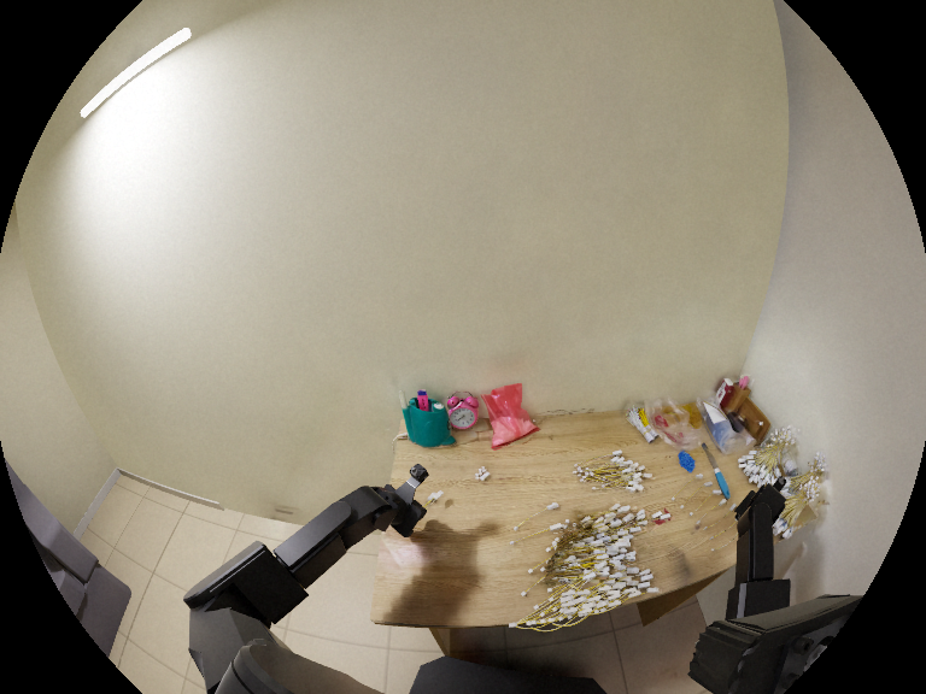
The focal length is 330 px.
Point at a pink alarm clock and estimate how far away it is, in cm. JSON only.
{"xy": [462, 417], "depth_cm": 89.8}
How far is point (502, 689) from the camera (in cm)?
58.4
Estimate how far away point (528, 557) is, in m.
0.569
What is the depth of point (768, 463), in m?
0.622
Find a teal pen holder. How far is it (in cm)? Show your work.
Location: (428, 435)
Edges: (406, 427), (449, 417)
Apparent size = √((449 − 406)² + (427 − 417)²) = 44 px
Actual size ≈ 12.3 cm
Distance from the camera = focal length × actual size / apparent size = 330 × 12.3 / 44 = 92.3 cm
